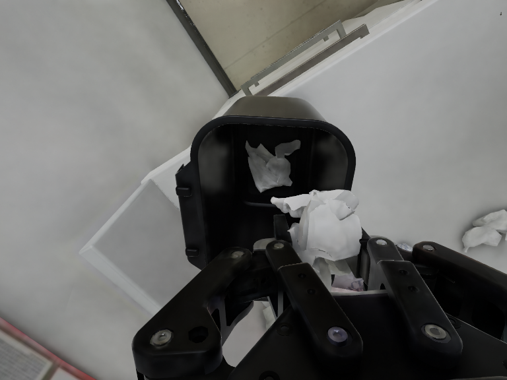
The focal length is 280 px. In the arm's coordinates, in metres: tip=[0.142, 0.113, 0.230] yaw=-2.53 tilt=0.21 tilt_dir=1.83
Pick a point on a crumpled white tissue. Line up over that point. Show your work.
Crumpled white tissue: at (488, 226)
Where the gripper would land: (292, 127)
Gap right in the picture ≈ 0.297 m
Gap up in the picture ≈ -0.142 m
Picture right, in the arm's axes = (cos(yaw), sin(yaw)) = (cos(-2.53), sin(-2.53)) = (-0.819, -0.574)
Picture up, in the arm's axes = (-sin(yaw), cos(yaw)) = (0.574, -0.819)
Move = gap right × picture right + gap up × picture up = 0.297 × (-0.819, -0.574) + (-0.142) × (0.574, -0.819) = (-0.325, -0.054) m
Goal = tip + move = (0.142, 0.113) + (-0.325, -0.054) = (-0.183, 0.059) m
Distance to move = √((-0.325)² + (-0.054)²) = 0.329 m
Lined up to begin with (within 0.02 m)? 0.329 ≥ 0.02, so no
